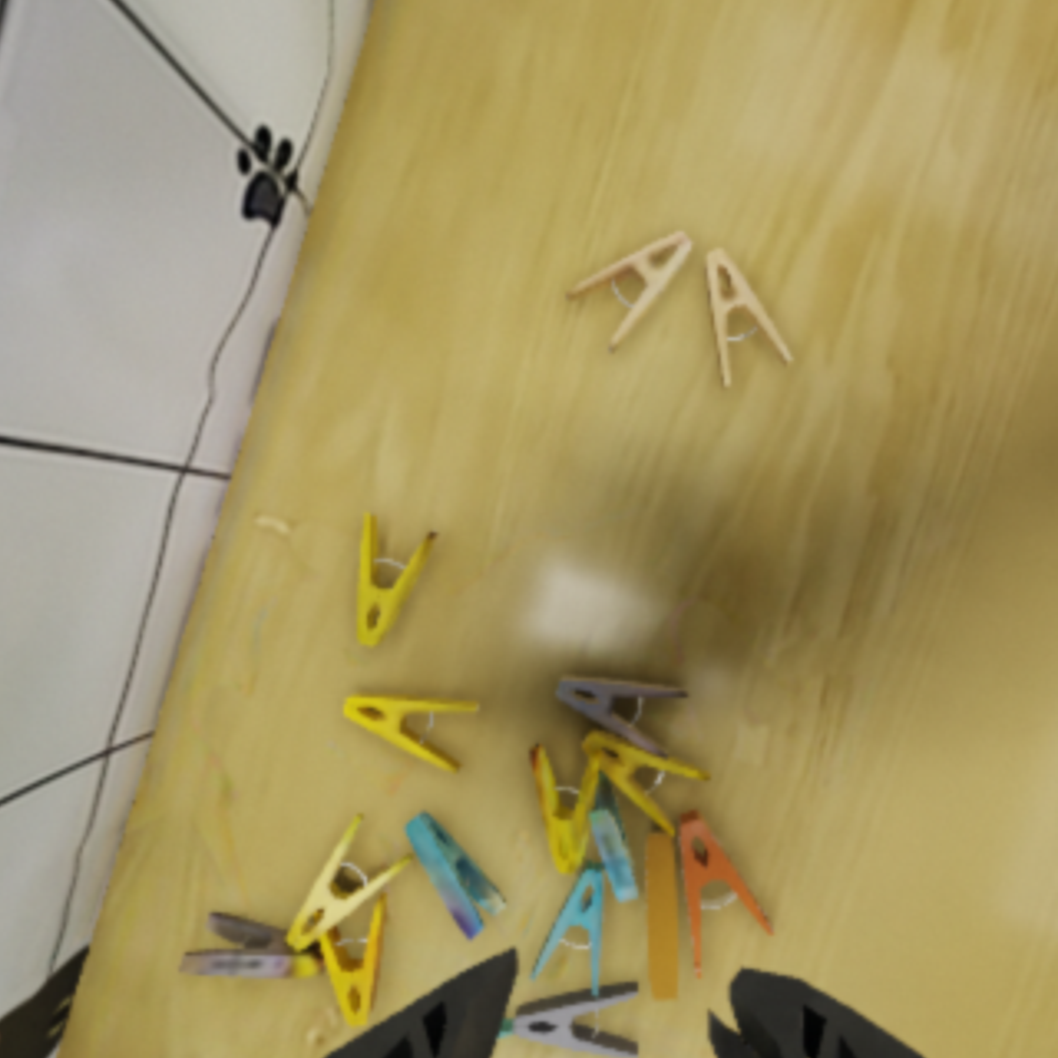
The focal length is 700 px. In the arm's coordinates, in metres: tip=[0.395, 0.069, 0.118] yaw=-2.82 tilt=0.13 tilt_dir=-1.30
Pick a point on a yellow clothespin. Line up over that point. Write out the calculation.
Yellow clothespin: pixel (338, 963)
Where the gripper would land: (626, 733)
Error right in the image ≈ -0.124 m
Error up in the image ≈ -0.097 m
Image right, in the arm's axes = (cos(yaw), sin(yaw)) = (cos(-2.82), sin(-2.82)) = (-0.949, -0.316)
Image up, in the arm's axes = (-sin(yaw), cos(yaw)) = (0.316, -0.949)
Move = error right × image right + error up × image up = -0.124 × (-0.949, -0.316) + (-0.097) × (0.316, -0.949) = (0.087, 0.131) m
Target = tip + move = (0.395, 0.069) + (0.087, 0.131) = (0.482, 0.200) m
Distance to move = √(0.087² + 0.131²) = 0.157 m
Lined up before the move (within 0.02 m)? 0.157 ≥ 0.02, so no
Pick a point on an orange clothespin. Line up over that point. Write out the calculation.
Orange clothespin: pixel (699, 871)
Where the gripper would land: (626, 733)
Error right in the image ≈ 0.031 m
Error up in the image ≈ -0.056 m
Image right, in the arm's axes = (cos(yaw), sin(yaw)) = (cos(-2.82), sin(-2.82)) = (-0.949, -0.316)
Image up, in the arm's axes = (-sin(yaw), cos(yaw)) = (0.316, -0.949)
Move = error right × image right + error up × image up = 0.031 × (-0.949, -0.316) + (-0.056) × (0.316, -0.949) = (-0.047, 0.043) m
Target = tip + move = (0.395, 0.069) + (-0.047, 0.043) = (0.348, 0.112) m
Distance to move = √((-0.047)² + 0.043²) = 0.064 m
Lined up before the move (within 0.02 m)? 0.064 ≥ 0.02, so no
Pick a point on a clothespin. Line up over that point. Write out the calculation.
Clothespin: pixel (262, 957)
Where the gripper would land: (626, 733)
Error right in the image ≈ -0.151 m
Error up in the image ≈ -0.088 m
Image right, in the arm's axes = (cos(yaw), sin(yaw)) = (cos(-2.82), sin(-2.82)) = (-0.949, -0.316)
Image up, in the arm's axes = (-sin(yaw), cos(yaw)) = (0.316, -0.949)
Move = error right × image right + error up × image up = -0.151 × (-0.949, -0.316) + (-0.088) × (0.316, -0.949) = (0.115, 0.131) m
Target = tip + move = (0.395, 0.069) + (0.115, 0.131) = (0.510, 0.200) m
Distance to move = √(0.115² + 0.131²) = 0.174 m
Lined up before the move (within 0.02 m)? 0.174 ≥ 0.02, so no
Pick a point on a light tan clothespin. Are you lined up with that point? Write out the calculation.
Light tan clothespin: pixel (748, 305)
Where the gripper would land: (626, 733)
Error right in the image ≈ 0.052 m
Error up in the image ≈ 0.182 m
Image right, in the arm's axes = (cos(yaw), sin(yaw)) = (cos(-2.82), sin(-2.82)) = (-0.949, -0.316)
Image up, in the arm's axes = (-sin(yaw), cos(yaw)) = (0.316, -0.949)
Move = error right × image right + error up × image up = 0.052 × (-0.949, -0.316) + 0.182 × (0.316, -0.949) = (0.008, -0.189) m
Target = tip + move = (0.395, 0.069) + (0.008, -0.189) = (0.403, -0.120) m
Distance to move = √(0.008² + (-0.189)²) = 0.189 m
Lined up (within 0.02 m)? 0.189 ≥ 0.02, so no
